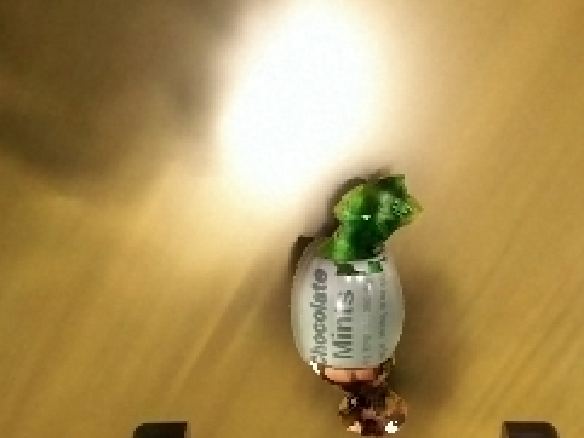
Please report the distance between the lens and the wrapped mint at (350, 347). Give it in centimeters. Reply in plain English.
I'd estimate 21.9 centimetres.

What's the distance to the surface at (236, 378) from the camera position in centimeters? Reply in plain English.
Somewhere near 24.1 centimetres.

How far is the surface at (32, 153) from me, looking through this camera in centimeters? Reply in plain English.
About 21.9 centimetres.

